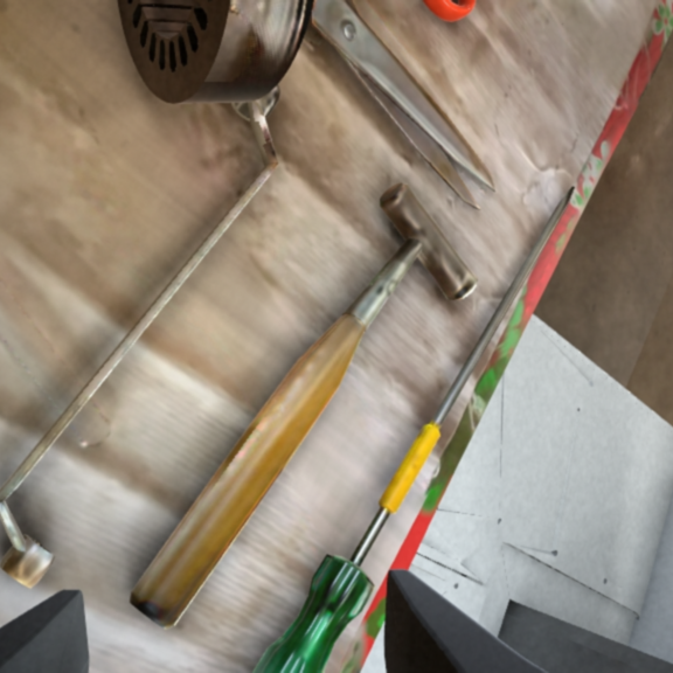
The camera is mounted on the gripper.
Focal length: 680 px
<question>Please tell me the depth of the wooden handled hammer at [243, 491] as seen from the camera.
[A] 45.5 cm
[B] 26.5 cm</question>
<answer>B</answer>
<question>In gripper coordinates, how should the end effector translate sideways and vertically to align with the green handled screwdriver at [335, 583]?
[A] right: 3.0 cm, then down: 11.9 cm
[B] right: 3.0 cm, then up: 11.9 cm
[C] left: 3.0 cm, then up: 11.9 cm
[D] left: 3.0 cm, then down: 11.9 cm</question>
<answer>A</answer>
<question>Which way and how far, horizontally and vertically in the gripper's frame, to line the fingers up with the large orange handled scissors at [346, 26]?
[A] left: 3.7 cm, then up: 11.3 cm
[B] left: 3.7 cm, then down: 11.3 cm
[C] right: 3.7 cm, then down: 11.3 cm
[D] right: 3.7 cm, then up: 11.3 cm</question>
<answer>D</answer>
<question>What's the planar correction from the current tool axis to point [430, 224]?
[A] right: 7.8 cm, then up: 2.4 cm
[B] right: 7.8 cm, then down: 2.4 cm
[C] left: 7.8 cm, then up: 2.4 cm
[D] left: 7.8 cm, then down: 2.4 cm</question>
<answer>A</answer>
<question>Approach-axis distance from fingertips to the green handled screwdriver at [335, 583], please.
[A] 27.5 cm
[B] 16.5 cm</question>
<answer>B</answer>
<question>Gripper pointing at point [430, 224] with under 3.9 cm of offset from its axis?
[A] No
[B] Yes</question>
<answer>A</answer>
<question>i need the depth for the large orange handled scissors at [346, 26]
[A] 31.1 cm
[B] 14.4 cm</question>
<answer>A</answer>
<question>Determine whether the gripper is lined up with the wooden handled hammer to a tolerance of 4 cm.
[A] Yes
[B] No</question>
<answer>B</answer>
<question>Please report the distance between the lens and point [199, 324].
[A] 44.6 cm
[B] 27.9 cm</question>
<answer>B</answer>
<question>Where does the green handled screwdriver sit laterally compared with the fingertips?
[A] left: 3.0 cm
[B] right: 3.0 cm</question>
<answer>B</answer>
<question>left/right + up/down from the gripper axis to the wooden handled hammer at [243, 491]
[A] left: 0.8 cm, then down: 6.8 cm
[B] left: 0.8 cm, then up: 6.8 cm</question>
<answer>A</answer>
